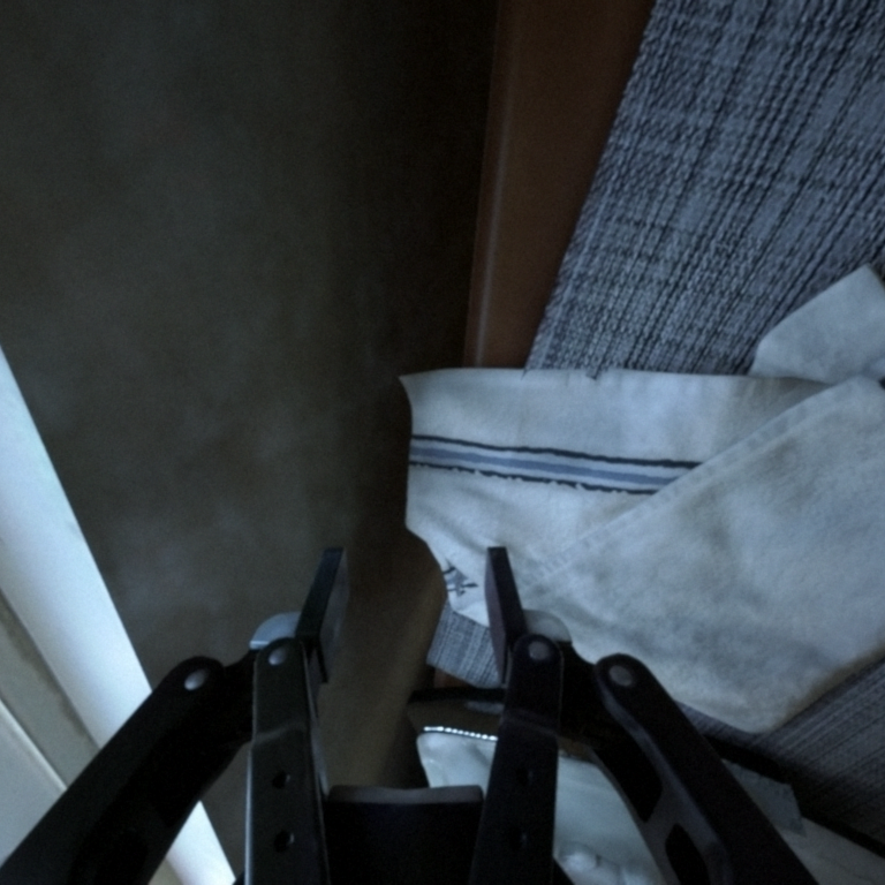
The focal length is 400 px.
> Is the target, the spot at pixel (338, 431), left or right of where the fingers are?
left
> Give the straight-line distance between the spot at pixel (375, 168) and the tool tip. Give it in millimeters. Digits only.
204
> Relative to my gripper, is the spot at pixel (468, 477) on the left or the right?
right
